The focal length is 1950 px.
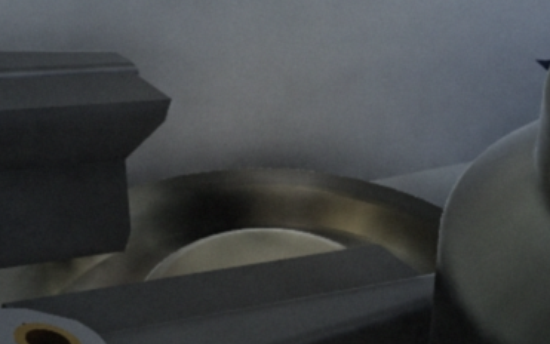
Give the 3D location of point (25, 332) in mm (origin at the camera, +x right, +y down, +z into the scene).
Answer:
(-21, 13, 163)

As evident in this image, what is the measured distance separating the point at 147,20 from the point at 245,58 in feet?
0.056

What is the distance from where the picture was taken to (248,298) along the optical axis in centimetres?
19.5

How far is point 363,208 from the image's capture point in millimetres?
279

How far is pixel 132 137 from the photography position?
239mm

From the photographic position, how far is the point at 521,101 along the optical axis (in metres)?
0.300

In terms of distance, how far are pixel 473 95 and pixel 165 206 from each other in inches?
2.04

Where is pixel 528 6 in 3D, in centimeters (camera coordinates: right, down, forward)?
(3.8, -2.4, 28.9)

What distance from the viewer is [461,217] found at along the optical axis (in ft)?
0.558

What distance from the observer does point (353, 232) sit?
27.9 centimetres

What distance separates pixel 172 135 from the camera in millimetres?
282

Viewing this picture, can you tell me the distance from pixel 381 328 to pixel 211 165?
0.302 ft

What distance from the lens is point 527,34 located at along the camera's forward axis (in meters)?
0.292

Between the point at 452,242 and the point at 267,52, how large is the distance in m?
0.113

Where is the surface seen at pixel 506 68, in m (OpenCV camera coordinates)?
(0.035, -0.016, 0.295)

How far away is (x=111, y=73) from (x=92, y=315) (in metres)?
0.064

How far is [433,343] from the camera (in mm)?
175
